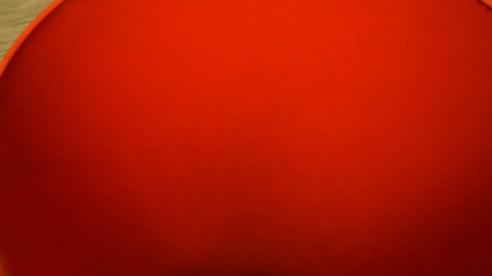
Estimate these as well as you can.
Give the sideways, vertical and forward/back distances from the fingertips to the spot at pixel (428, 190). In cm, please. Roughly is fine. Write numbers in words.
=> Four centimetres right, then zero centimetres up, then one centimetre forward
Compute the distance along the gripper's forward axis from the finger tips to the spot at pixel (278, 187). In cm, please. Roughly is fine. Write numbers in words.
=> Four centimetres
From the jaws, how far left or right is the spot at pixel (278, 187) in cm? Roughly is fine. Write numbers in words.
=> One centimetre right
